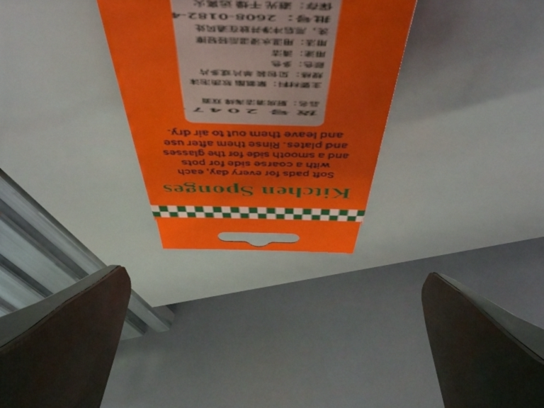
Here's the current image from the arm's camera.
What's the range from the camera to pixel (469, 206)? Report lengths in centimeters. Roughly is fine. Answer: The depth is 23 centimeters.
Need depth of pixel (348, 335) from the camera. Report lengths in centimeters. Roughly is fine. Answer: Its depth is about 28 centimeters.
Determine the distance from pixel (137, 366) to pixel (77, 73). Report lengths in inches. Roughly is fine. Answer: That's roughly 8 inches.
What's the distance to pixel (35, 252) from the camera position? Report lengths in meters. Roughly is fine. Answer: Somewhere near 0.26 meters.
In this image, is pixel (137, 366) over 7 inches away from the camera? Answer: Yes.
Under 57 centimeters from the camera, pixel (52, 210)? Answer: Yes.
